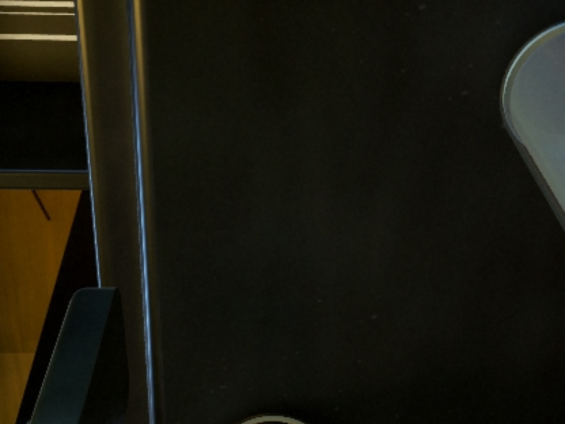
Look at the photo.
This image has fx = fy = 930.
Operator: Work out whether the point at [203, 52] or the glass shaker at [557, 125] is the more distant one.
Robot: The point at [203, 52] is the farther one.
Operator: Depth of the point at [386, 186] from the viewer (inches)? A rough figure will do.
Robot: The point at [386, 186] sits about 11 in away.
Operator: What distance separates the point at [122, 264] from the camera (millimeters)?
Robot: The camera is 295 mm from the point at [122, 264].
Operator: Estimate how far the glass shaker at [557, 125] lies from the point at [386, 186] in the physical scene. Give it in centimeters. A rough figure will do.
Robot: About 7 cm apart.
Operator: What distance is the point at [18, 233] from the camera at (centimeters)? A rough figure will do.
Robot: Around 165 cm.
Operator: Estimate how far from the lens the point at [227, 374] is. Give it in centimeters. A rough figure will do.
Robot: 31 cm or so.
